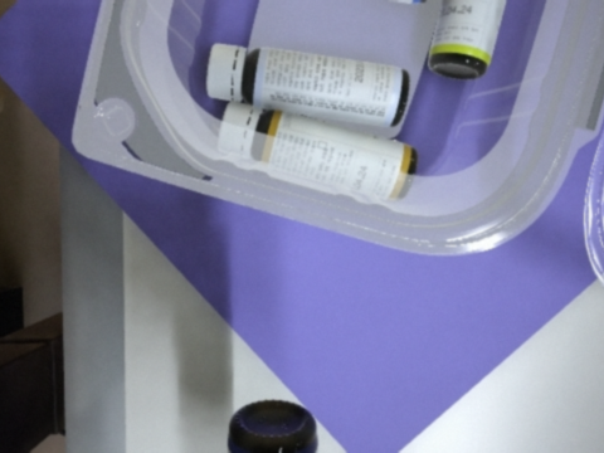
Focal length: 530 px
Looking at this photo, is the bottle seen at (230, 73) or the point at (365, 414) farther from where the picture was taken? Reply in plain English.
It would be the point at (365, 414).
Work out how far the point at (452, 341) is from the camera's viewpoint. Reply in plain English.
I'd say 23.7 centimeters.
distance the bottle seen at (230, 73) and the point at (452, 341)
Reply in plain English.
Close to 14.8 centimeters.
From this vantage point, how far off is the point at (267, 413)? Reply in plain English.
Depth: 14.5 centimeters.
Camera-to-point at (86, 366) range? Reply in plain English.
It's about 24.0 centimeters away.
Out of the point at (48, 452) and the point at (206, 403), which is closer in? Reply in plain English.
That's the point at (206, 403).
Estimate the camera's range to the point at (125, 256). Reply in plain English.
It's about 23.0 centimeters away.
